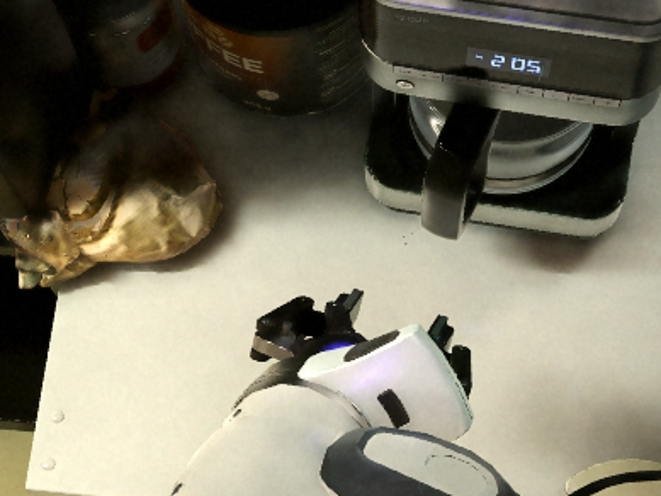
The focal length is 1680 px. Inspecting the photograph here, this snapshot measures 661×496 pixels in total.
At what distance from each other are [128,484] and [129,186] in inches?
8.92

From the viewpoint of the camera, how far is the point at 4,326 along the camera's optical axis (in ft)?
7.00

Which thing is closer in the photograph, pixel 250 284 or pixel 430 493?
pixel 430 493

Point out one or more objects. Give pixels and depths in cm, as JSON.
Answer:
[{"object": "small jar", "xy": [163, 60], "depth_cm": 133.0}, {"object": "crumpled bag", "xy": [107, 187], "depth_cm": 128.5}]

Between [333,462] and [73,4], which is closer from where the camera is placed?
[333,462]

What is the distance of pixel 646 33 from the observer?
0.98 metres

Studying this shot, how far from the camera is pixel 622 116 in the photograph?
3.558 ft

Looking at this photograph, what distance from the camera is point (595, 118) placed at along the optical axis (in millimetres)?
1093

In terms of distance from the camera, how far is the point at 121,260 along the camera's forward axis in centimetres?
129.4

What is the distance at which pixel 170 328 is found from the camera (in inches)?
51.48

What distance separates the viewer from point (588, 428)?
126.8 cm

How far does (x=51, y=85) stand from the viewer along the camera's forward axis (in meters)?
1.31

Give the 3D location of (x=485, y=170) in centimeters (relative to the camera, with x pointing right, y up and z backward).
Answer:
(11.2, 5.6, -122.1)

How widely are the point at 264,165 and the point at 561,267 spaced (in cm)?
25.0

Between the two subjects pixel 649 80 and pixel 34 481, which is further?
pixel 34 481

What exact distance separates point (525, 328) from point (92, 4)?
1.344ft

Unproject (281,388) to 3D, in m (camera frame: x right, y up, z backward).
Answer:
(-0.026, -0.073, -0.878)

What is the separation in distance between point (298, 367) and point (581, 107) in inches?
11.61
